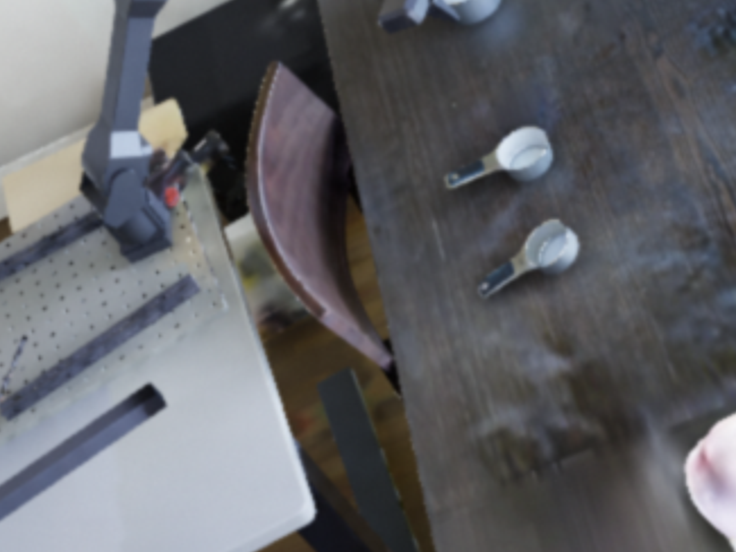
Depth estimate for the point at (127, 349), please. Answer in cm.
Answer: 187 centimeters
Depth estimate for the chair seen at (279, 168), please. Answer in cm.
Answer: 195 centimeters
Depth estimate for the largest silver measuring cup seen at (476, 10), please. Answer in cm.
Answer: 205 centimeters
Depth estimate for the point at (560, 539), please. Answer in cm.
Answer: 155 centimeters
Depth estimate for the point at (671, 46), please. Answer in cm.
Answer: 189 centimeters
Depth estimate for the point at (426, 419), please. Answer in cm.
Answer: 171 centimeters
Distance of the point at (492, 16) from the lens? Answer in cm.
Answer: 206 centimeters
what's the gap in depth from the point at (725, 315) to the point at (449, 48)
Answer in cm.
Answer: 44 centimeters
